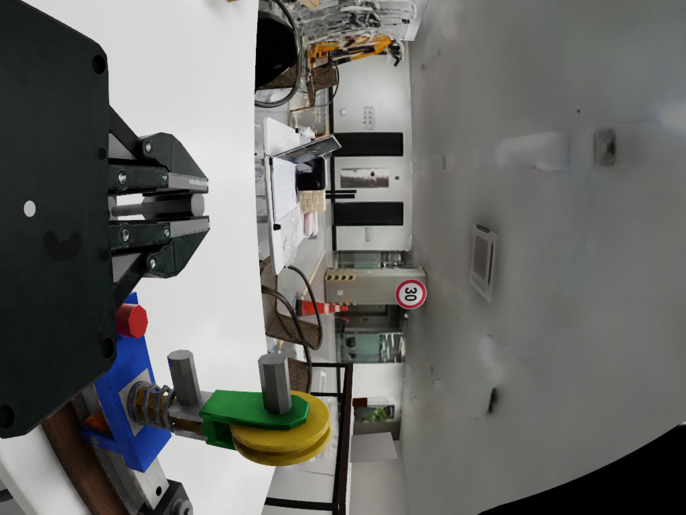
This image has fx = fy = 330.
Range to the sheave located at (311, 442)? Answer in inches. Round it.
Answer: It's about 6 inches away.
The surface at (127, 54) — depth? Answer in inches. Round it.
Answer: Its depth is about 9 inches.
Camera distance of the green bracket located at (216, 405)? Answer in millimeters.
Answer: About 162 millimeters.
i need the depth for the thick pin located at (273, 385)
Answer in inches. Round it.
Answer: Maybe 6 inches.
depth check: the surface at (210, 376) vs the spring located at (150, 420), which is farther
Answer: It would be the surface at (210, 376).
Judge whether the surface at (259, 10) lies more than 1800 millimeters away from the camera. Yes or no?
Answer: no
